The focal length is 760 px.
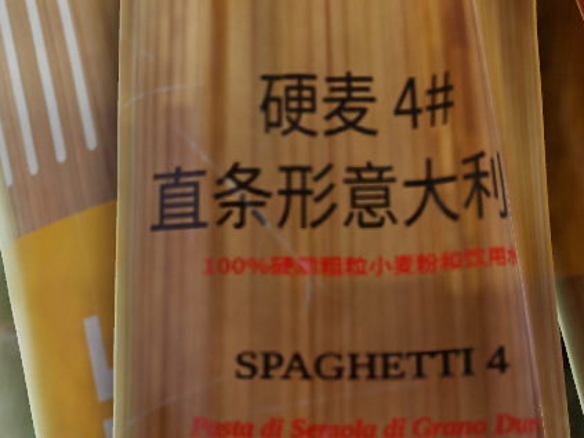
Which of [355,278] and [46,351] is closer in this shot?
[355,278]

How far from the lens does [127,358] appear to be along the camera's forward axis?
0.353 feet

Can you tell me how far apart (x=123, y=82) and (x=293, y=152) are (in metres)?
0.03

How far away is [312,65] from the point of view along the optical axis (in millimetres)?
111

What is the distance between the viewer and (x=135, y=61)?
0.12m

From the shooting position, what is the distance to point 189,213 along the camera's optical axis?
0.11 meters

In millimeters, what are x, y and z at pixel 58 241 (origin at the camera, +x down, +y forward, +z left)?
(4, 127, 39)

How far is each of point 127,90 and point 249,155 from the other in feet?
0.08

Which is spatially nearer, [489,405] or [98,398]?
[489,405]

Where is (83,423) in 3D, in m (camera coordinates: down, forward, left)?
(0.033, 0.121, 0.033)

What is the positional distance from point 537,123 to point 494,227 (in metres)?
0.03

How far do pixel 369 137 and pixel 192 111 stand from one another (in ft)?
0.09

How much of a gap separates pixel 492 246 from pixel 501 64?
0.04 metres

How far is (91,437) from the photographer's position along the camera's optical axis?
0.12m

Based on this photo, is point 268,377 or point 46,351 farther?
point 46,351

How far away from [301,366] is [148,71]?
50mm

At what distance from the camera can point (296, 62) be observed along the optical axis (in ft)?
0.36

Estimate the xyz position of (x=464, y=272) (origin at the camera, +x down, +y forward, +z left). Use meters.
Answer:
(0.007, 0.103, -0.023)

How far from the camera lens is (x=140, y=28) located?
0.12 m

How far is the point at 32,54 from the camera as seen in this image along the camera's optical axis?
134 millimetres

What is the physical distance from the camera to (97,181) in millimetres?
126
